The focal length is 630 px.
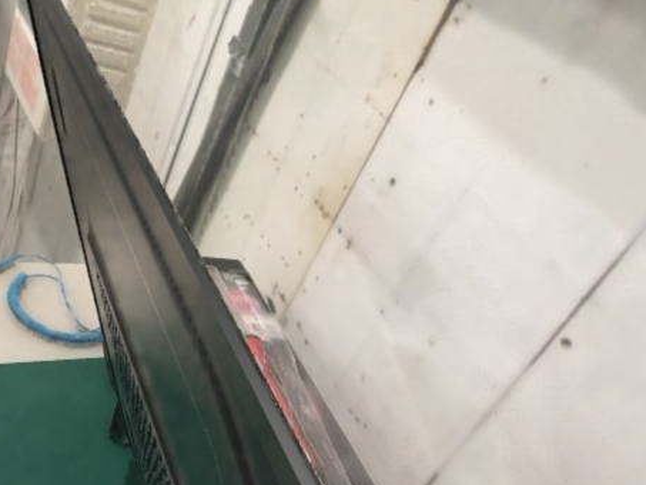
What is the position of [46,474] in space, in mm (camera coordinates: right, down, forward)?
(-221, 184, 474)

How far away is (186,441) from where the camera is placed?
0.16 metres

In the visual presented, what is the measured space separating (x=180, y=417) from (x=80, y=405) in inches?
17.29

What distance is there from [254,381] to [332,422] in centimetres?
39.9

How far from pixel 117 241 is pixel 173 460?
0.07 m

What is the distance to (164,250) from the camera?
0.12m

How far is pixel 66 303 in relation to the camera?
0.65m

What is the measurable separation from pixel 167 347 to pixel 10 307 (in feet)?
1.72

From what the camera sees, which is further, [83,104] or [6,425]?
[6,425]

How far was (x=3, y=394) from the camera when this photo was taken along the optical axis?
517 millimetres

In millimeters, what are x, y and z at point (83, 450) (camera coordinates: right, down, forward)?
(-203, 175, 508)

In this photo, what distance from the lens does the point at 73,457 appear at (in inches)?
19.61

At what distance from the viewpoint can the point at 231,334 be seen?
0.09 m

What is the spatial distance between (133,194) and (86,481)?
16.67 inches

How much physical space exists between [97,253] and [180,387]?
150mm

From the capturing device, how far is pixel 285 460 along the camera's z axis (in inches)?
2.79

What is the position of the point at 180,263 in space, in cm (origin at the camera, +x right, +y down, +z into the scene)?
(-2.4, 0.3, 10.2)

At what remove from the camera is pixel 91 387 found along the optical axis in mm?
567

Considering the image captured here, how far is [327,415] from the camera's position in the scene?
0.46m
